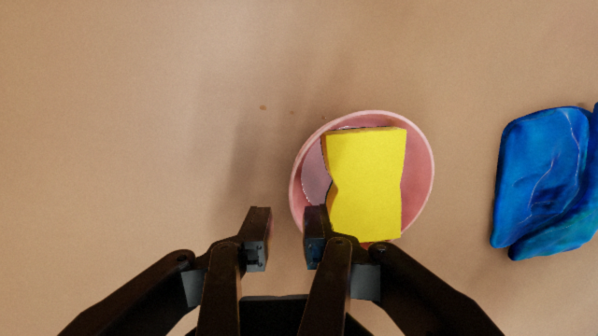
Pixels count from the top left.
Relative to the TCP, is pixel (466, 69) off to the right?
yes
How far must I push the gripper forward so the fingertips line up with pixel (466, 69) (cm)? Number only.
10.9
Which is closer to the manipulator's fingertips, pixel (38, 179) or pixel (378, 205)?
pixel (378, 205)
